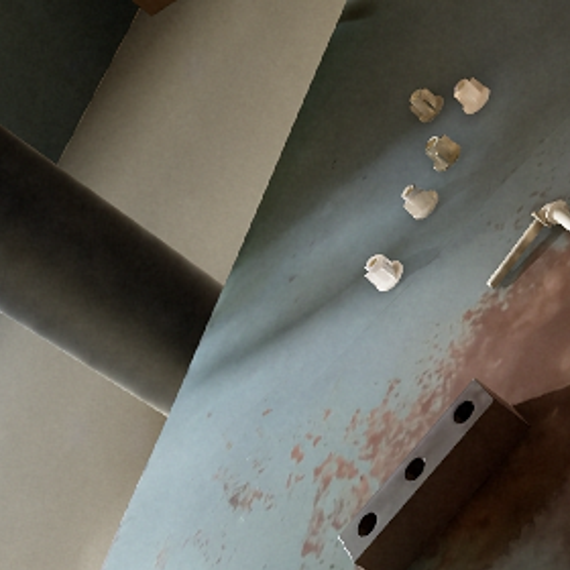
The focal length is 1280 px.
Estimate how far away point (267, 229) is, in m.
1.080
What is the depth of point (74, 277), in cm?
127.4
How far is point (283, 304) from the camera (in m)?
0.986
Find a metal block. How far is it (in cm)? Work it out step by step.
Pixel: (422, 511)
Endpoints: (359, 567), (504, 400)
Span in pixels = sqrt((504 - 359)**2 + (567 - 400)**2) = 221 px
Physical span ~ 12.1 cm
Distance = focal length * physical span / span in pixels = 1280 * 12.1 / 221 = 70.1 cm
